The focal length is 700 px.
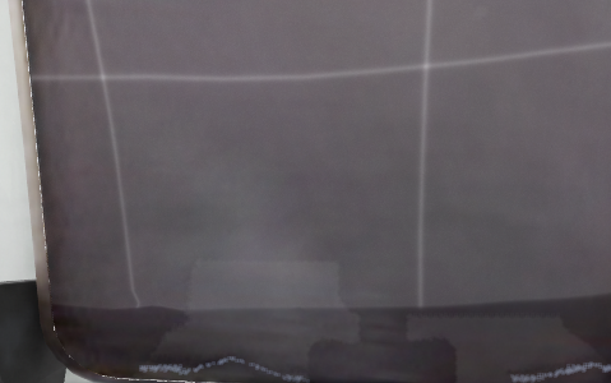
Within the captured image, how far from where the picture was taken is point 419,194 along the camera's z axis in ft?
0.25

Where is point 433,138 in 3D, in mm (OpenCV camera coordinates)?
(14, -6, 73)

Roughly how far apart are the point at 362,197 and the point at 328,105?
0.01m

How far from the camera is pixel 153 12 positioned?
2.84 inches

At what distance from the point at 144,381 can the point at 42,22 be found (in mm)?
43

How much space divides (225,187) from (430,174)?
23 mm

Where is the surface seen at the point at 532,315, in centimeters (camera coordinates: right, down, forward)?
(2.6, 1.4, 7.9)

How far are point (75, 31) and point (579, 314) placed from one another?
0.06 meters

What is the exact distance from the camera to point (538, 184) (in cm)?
7.4

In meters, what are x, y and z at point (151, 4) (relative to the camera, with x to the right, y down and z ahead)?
(-0.016, -0.019, 0.072)

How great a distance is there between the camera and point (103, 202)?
0.08 m

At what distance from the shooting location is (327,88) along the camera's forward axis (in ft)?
0.24

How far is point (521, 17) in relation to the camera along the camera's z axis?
68 millimetres

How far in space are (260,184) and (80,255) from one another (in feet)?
0.07

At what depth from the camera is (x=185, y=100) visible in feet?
0.25

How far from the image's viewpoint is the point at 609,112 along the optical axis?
71mm

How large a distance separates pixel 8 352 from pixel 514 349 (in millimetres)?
57

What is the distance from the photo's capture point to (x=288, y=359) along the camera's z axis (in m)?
0.08
